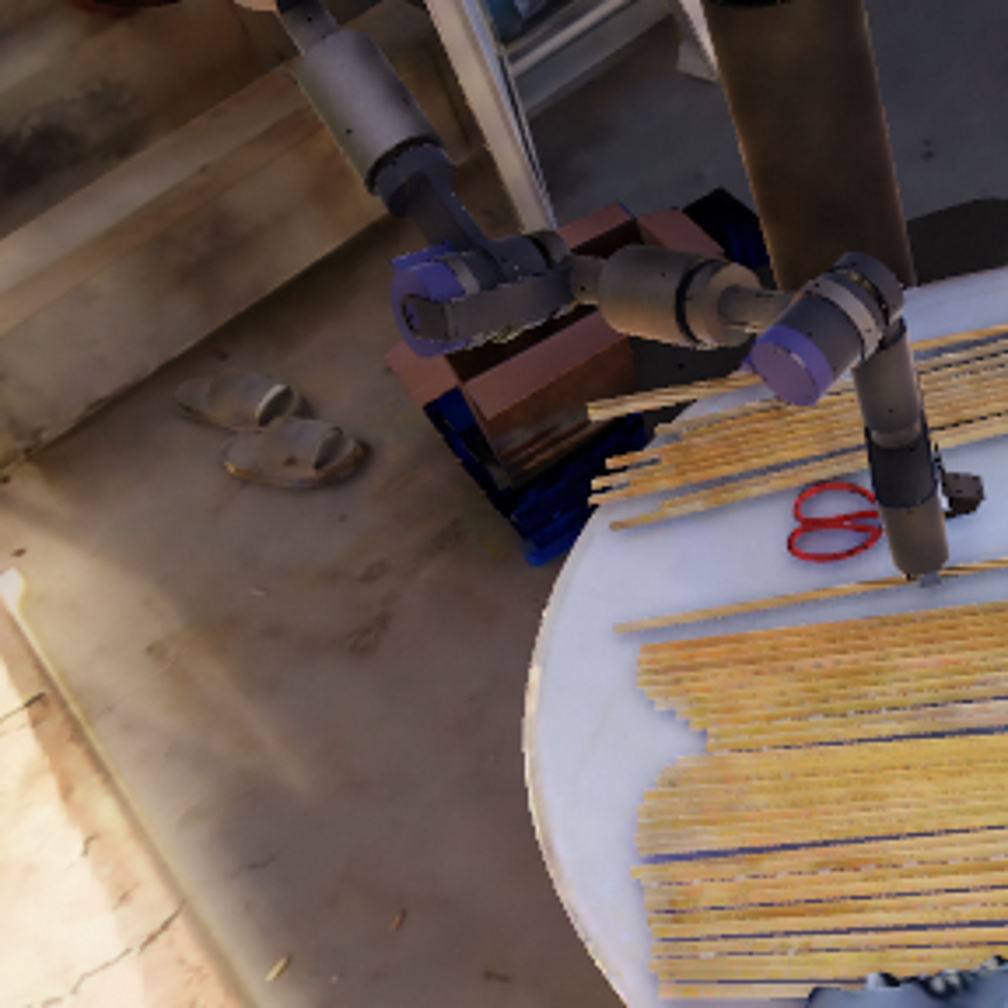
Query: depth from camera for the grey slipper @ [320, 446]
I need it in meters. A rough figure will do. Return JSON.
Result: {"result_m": 2.7}
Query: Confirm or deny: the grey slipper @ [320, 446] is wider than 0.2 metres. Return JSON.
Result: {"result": false}
